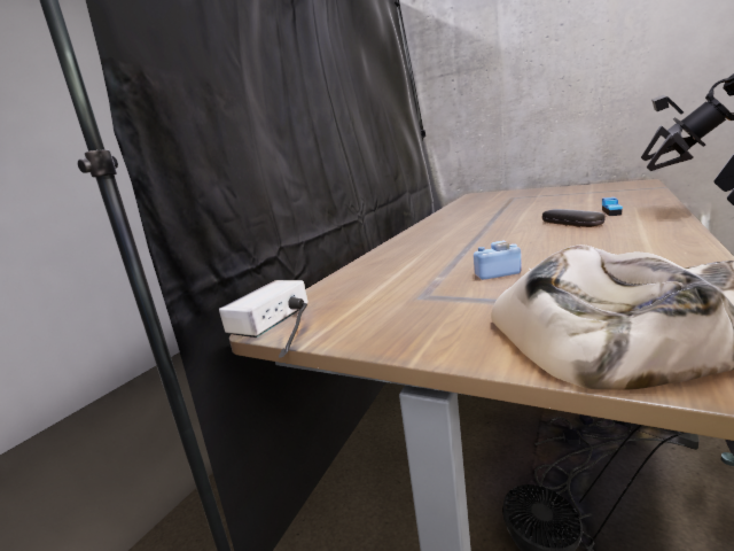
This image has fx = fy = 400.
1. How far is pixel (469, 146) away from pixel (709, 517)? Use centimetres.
Estimated: 151 cm.
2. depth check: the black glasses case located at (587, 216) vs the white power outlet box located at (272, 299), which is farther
The black glasses case lies farther out.
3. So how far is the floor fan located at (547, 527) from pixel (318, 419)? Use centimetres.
Somewhere around 70 cm.
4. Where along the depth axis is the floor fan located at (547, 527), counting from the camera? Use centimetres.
The depth is 110 cm.
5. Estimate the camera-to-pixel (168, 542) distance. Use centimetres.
Close to 133 cm.
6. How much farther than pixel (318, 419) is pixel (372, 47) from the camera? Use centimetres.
Something like 46 cm.
